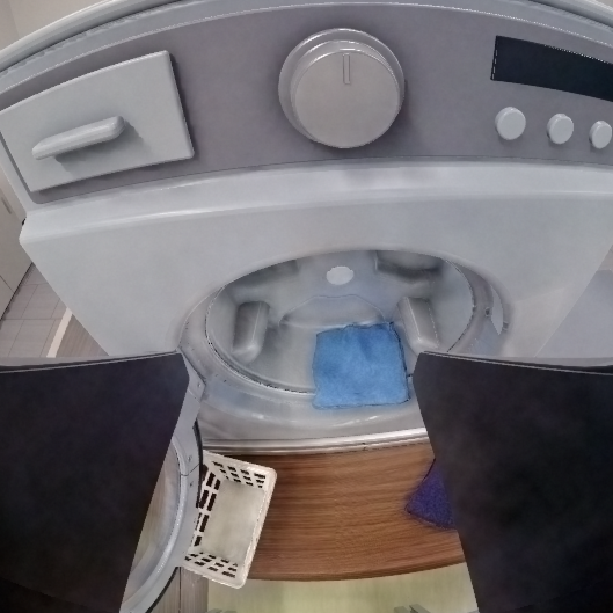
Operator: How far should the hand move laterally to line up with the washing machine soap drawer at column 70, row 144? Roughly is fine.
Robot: Left 4 inches
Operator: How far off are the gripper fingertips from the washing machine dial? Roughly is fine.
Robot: 4 inches
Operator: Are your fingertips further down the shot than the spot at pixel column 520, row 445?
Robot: No
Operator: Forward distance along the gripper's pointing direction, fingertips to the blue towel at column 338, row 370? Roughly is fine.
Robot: 8 inches
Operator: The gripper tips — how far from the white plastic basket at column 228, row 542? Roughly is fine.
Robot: 16 inches
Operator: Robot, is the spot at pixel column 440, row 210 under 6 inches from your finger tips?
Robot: Yes
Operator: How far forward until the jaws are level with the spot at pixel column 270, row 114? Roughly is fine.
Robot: 3 inches
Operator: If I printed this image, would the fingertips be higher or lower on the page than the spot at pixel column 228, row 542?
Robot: Higher
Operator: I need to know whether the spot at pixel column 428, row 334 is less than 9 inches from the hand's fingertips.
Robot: No
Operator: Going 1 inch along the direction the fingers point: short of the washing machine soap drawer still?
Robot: Yes
